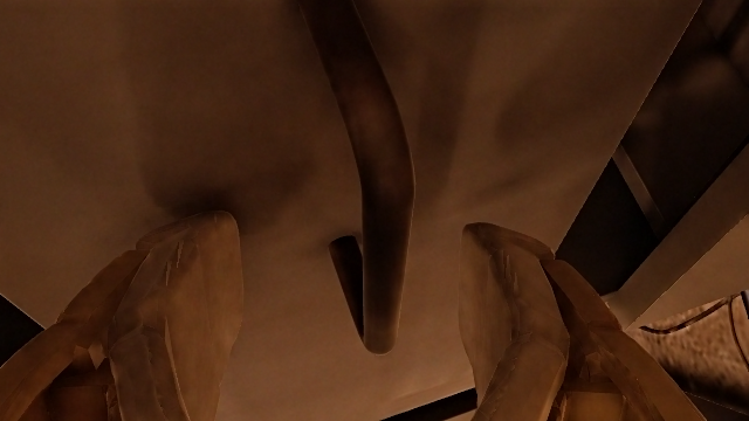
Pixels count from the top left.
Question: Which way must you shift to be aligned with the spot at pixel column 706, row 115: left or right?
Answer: Right.

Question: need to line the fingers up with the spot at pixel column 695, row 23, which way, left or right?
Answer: Right.

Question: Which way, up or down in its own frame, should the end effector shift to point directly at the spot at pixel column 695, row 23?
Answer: Down.

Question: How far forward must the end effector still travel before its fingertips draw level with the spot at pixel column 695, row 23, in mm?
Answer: Roughly 330 millimetres.

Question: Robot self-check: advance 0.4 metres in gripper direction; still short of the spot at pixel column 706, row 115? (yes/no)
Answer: No.

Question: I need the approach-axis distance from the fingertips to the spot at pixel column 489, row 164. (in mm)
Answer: Roughly 23 millimetres.

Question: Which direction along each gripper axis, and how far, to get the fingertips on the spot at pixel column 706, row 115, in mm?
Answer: 195 millimetres to the right, 65 millimetres down, 278 millimetres forward.

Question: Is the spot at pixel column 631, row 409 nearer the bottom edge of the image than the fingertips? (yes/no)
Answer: Yes.

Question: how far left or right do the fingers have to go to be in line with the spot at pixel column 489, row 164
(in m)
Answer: 0.031 metres to the right.

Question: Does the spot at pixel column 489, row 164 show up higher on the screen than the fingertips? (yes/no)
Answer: Yes.

